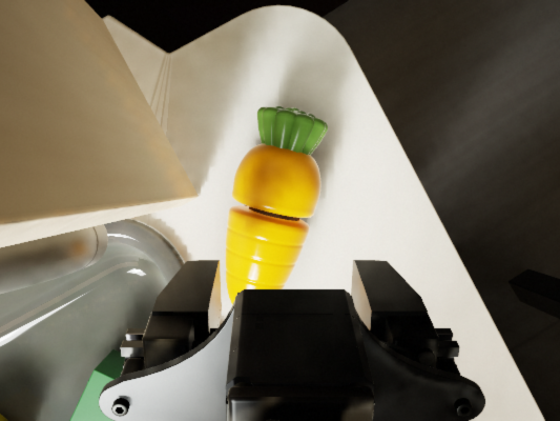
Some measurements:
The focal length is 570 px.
- Depth-wise, pixel 261,234 or pixel 17,193: which comes first?
- Pixel 17,193
- Distance of the orange carrot at 275,234 from the lens (meters)?
- 0.236 m
- What is the depth value of pixel 218,198 (meters)?
- 0.271 m
- Pixel 397,134 vs pixel 210,136, which is nearer the lens?
- Pixel 210,136
- need distance the orange carrot at 275,234 to pixel 218,198
(in meters)
- 0.047 m
- I'd like to know the distance between pixel 509,153 and pixel 210,136. (in meters)
- 0.677 m
- What distance is pixel 509,153 from the camera at (meters)?
- 0.838 m
- What's the depth to pixel 407,106 (meters)?
- 0.831 m
